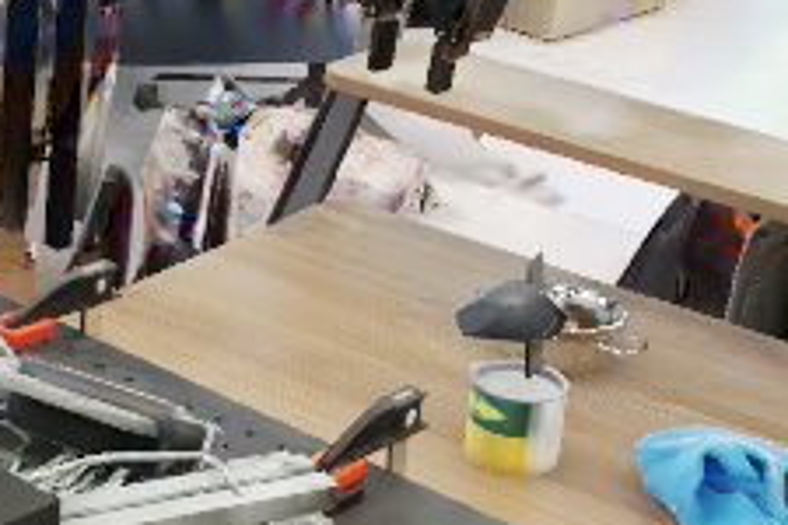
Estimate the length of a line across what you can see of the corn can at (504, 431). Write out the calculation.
True span ≈ 6.3 cm
Edges: (466, 427), (560, 438)
Span in pixels = √((560 − 466)² + (438 − 427)²) = 95 px
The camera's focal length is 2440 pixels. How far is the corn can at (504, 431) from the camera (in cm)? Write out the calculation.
Depth = focal length × true span ÷ span in pixels = 2440 × 6.3 ÷ 95 = 161.8 cm
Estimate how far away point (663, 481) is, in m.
1.610
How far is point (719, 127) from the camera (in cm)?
198.0
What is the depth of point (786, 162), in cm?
190.7
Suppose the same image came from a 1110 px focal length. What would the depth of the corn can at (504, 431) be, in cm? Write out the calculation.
Depth = focal length × true span ÷ span in pixels = 1110 × 6.3 ÷ 95 = 73.6 cm
